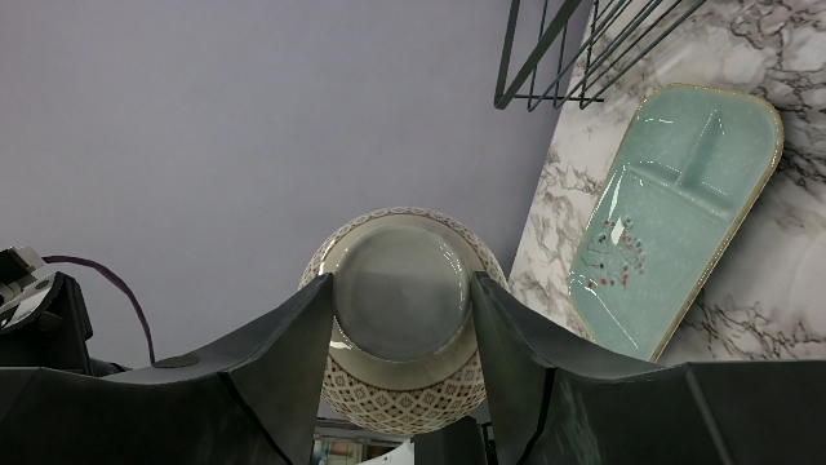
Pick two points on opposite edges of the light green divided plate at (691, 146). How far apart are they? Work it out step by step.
Real span ≈ 22.1 cm
Edges: (588, 334), (734, 91)
Apparent span = √((734 − 588)² + (334 − 91)²) = 283 px
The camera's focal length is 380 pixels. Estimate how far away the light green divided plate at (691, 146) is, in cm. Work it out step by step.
Depth = focal length × real span ÷ apparent span = 380 × 22.1 ÷ 283 = 29.7 cm
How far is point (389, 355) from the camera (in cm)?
13.9
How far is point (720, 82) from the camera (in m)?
0.277
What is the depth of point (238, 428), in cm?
7.5
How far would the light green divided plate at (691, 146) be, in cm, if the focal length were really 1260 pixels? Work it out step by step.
Depth = focal length × real span ÷ apparent span = 1260 × 22.1 ÷ 283 = 98.4 cm
